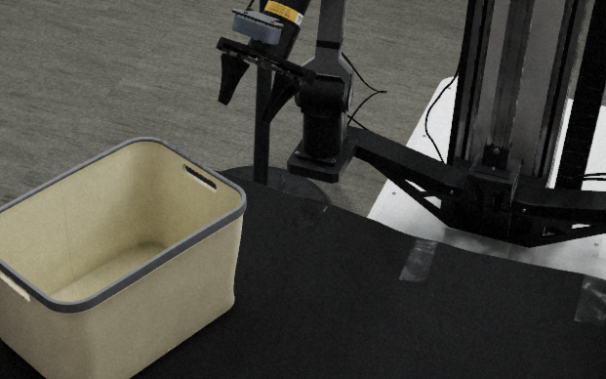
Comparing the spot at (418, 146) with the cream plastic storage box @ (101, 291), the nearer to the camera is the cream plastic storage box @ (101, 291).
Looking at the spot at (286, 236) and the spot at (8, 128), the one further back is the spot at (8, 128).
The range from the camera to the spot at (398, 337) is 1.58 metres.
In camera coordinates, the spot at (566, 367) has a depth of 1.55 metres.
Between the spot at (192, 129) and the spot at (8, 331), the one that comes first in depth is the spot at (8, 331).
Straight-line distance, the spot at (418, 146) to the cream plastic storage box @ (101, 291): 1.11 metres.
